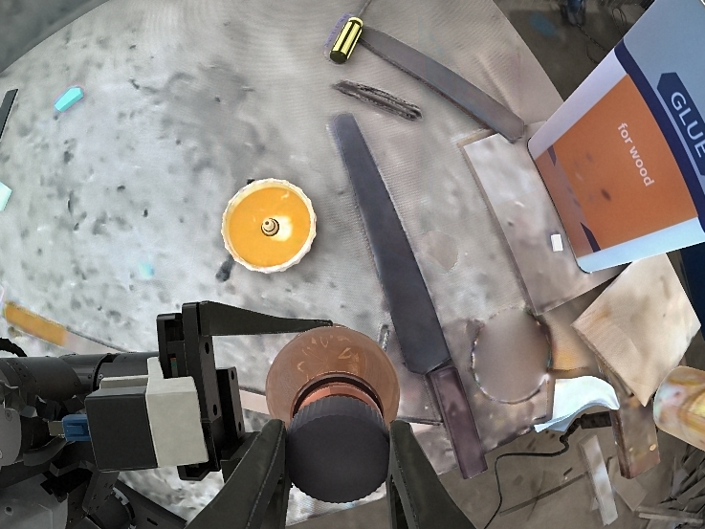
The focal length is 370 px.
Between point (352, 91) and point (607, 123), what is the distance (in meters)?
0.29

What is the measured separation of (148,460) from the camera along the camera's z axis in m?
0.11

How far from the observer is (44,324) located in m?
0.37

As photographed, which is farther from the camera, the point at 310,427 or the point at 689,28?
the point at 689,28

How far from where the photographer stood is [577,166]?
1.071 feet

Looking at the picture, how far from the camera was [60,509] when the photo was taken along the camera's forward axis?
5.99 inches

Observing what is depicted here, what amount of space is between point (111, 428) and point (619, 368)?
18.62 inches

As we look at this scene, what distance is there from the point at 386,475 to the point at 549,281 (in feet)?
1.20

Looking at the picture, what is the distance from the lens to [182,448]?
116mm

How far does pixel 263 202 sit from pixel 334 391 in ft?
1.07

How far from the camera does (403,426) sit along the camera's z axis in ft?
0.29

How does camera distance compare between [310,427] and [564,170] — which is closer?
[310,427]

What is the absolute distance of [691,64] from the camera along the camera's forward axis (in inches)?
6.00

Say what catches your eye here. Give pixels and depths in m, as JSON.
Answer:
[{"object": "yellow round lid", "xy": [266, 238], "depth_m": 0.395}, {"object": "board", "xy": [538, 261], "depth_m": 0.387}, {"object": "flat grey bar", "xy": [415, 63], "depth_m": 0.430}, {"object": "hand saw", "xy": [405, 280], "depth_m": 0.386}, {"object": "long flat stick", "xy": [22, 318], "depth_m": 0.374}, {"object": "dark bottle cap", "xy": [342, 435], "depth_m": 0.088}]

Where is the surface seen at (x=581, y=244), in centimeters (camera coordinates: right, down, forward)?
(25.6, -2.3, 36.3)

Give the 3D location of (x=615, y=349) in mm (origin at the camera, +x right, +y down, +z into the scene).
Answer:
(308, 99, 353)

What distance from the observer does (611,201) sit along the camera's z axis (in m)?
0.29
